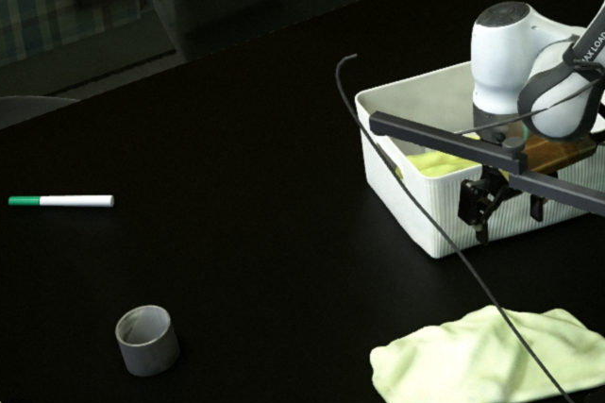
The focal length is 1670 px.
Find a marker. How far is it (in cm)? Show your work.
Location: (22, 202)
Endpoints: (8, 201), (113, 201)
Span in the image = 113 - 8 = 105 px
True span: about 18.4 cm
Depth = focal length * true span / span in the image = 1670 * 18.4 / 105 = 292.6 cm
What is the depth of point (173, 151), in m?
2.939
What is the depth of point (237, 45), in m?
3.252
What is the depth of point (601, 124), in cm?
276.0
